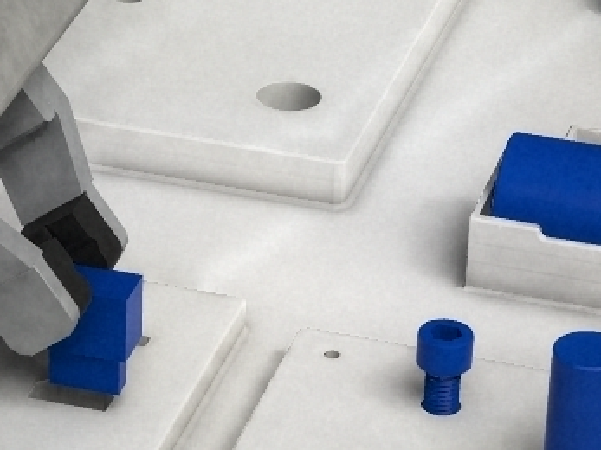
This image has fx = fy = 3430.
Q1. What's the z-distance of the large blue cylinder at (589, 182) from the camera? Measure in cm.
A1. The range from the camera to the large blue cylinder at (589, 182) is 83.0 cm.

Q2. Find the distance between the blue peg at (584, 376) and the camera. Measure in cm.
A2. The image puts the blue peg at (584, 376) at a depth of 71.8 cm.

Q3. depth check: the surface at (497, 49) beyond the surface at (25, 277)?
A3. Yes

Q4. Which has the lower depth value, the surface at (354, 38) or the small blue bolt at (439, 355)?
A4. Of the surface at (354, 38) and the small blue bolt at (439, 355), the lower depth value goes to the small blue bolt at (439, 355).

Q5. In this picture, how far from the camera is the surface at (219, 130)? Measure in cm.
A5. From where the picture was taken, the surface at (219, 130) is about 88.1 cm away.

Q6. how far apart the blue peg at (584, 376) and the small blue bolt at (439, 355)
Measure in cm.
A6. As the crow flies, the blue peg at (584, 376) to the small blue bolt at (439, 355) is 5.6 cm.

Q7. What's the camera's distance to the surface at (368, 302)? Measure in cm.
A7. In camera coordinates, the surface at (368, 302) has a depth of 83.5 cm.

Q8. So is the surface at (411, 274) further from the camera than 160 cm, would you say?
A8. No

